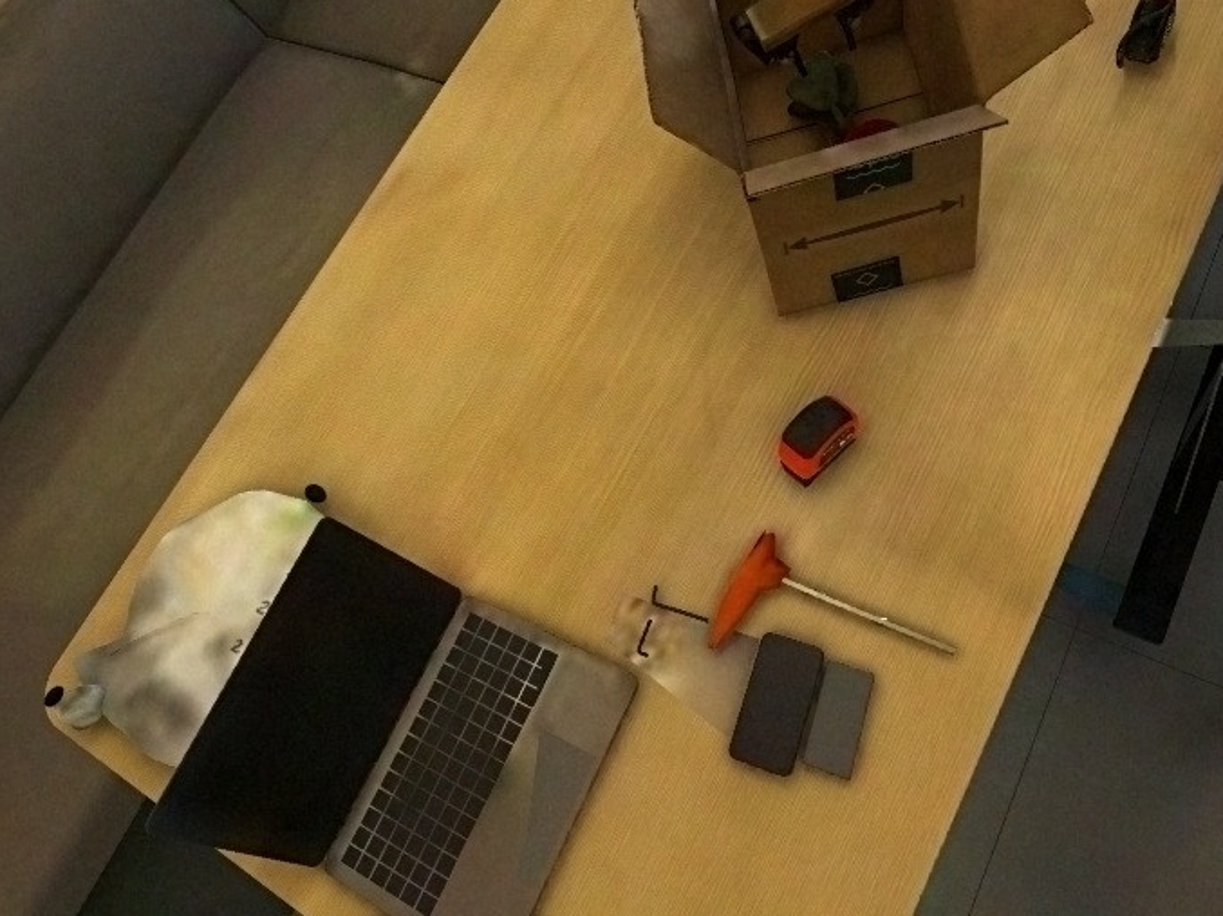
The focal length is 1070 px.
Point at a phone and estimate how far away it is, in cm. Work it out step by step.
Position in the image: (801, 665)
Opposite edges: (758, 767), (796, 640)
Size in the image = √((796 - 758)² + (767 - 640)²) = 133 px
True size ≈ 11.7 cm
Distance = focal length · true size / size in the image = 1070 · 11.7 / 133 = 94.1 cm
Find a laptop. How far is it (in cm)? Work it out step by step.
Position in the image: (244, 786)
Opposite edges: (233, 672), (565, 843)
Size in the image = √((565 - 233)² + (843 - 672)²) = 373 px
True size ≈ 33.1 cm
Distance = focal length · true size / size in the image = 1070 · 33.1 / 373 = 95.0 cm
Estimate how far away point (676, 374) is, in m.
1.141
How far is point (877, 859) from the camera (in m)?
0.909
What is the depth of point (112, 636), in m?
1.184
